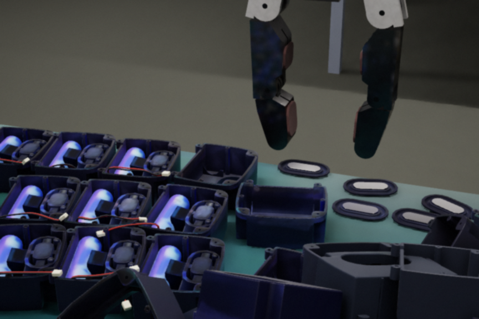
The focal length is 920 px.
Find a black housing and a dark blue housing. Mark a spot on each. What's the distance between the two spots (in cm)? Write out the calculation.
Black housing: pixel (93, 300), depth ≈ 57.9 cm
Dark blue housing: pixel (303, 219), depth ≈ 75.0 cm
Gap in the image plane ≈ 14.2 cm
Depth gap = 75.0 − 57.9 = 17.1 cm
Distance = √(gap in the image plane² + depth gap²) = √(14.2² + 17.1²) = 22.2 cm
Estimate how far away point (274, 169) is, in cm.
89.4
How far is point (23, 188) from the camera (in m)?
0.808
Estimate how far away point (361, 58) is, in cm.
83.3
